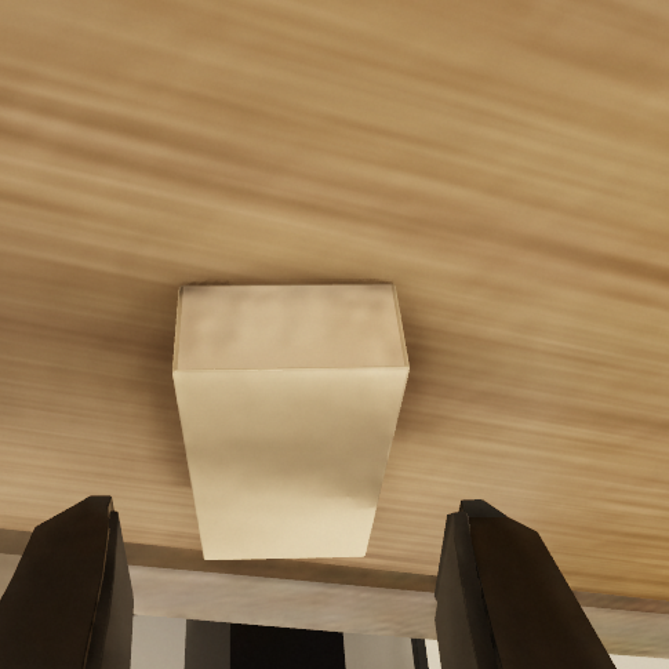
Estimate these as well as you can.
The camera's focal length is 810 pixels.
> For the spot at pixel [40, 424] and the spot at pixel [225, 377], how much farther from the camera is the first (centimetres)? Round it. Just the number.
3
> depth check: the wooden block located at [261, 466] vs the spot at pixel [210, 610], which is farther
spot at pixel [210, 610]
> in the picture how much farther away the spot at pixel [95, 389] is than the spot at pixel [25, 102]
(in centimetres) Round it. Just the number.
4
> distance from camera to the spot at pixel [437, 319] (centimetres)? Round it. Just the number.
12
